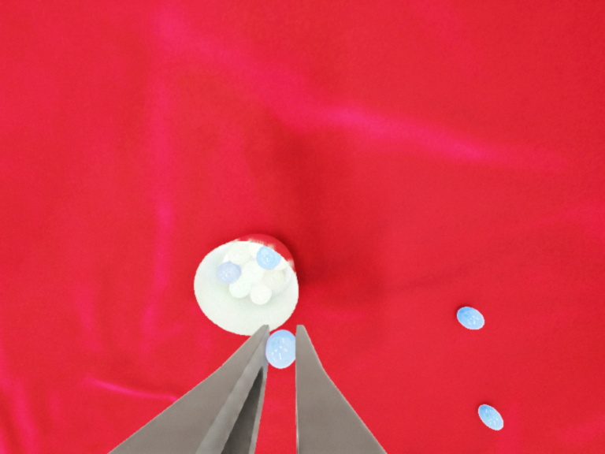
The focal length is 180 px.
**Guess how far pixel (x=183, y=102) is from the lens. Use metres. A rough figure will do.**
The depth is 0.10 m.

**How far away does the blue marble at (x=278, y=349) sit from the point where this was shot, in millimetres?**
72 mm.

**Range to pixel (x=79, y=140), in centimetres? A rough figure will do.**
That's 11 cm.

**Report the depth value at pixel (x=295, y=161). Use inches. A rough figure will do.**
Close to 4 in.

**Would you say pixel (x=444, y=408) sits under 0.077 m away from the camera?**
no

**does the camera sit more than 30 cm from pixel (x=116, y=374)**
no

